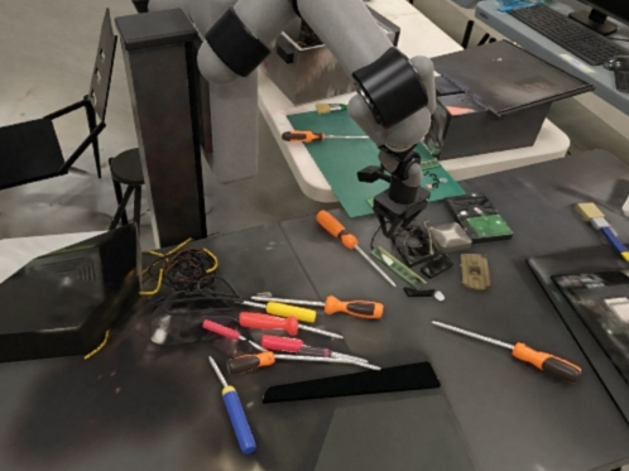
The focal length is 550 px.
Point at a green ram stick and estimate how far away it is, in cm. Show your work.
Position in the image: (392, 264)
Edge pixels: (374, 250), (422, 286)
Apparent span = √((422 - 374)² + (286 - 250)²) = 60 px
Physical span ≈ 13.1 cm
Distance = focal length × physical span / apparent span = 550 × 13.1 / 60 = 120.1 cm
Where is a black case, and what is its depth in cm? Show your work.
Position in the image: (19, 311)
Edge pixels: (24, 266), (56, 357)
Apparent span = √((56 - 24)² + (357 - 266)²) = 96 px
Physical span ≈ 19.3 cm
Distance = focal length × physical span / apparent span = 550 × 19.3 / 96 = 110.6 cm
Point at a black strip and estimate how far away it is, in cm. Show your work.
Position in the image: (313, 389)
Edge pixels: (266, 389), (435, 374)
Apparent span = √((435 - 266)² + (389 - 374)²) = 170 px
Physical span ≈ 30.6 cm
Distance = focal length × physical span / apparent span = 550 × 30.6 / 170 = 99.0 cm
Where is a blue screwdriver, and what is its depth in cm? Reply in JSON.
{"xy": [236, 414], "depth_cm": 93.0}
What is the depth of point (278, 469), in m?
0.887
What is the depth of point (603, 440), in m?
0.915
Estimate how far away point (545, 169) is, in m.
1.441
